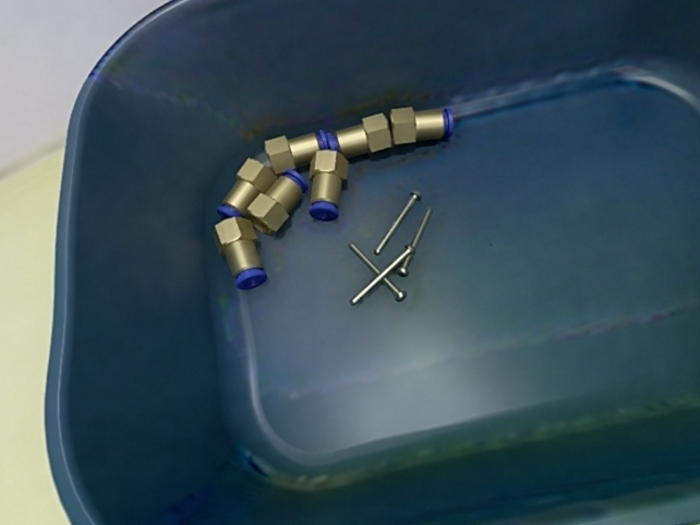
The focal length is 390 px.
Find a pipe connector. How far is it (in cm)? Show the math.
Pixel: (322, 202)
Edge pixels: (321, 220), (331, 150)
Size in the image = √((331 - 321)² + (220 - 150)²) = 71 px
Physical size ≈ 2.9 cm
Distance from the camera = focal length × physical size / size in the image = 390 × 2.9 / 71 = 15.9 cm
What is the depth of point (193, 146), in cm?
15.5
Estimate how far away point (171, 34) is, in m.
0.13
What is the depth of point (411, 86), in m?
0.17
